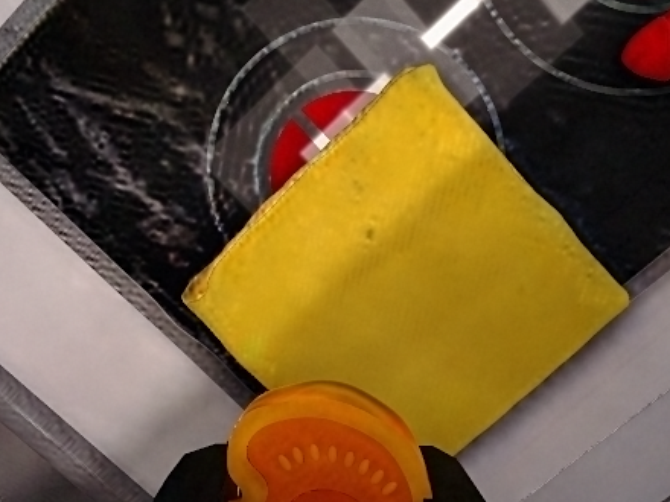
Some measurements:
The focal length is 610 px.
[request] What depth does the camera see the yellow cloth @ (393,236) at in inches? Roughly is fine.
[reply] about 7 inches
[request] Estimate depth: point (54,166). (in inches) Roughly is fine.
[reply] about 7 inches
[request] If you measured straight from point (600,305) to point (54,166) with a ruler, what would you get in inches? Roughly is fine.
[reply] about 7 inches
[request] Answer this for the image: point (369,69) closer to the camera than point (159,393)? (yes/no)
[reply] yes
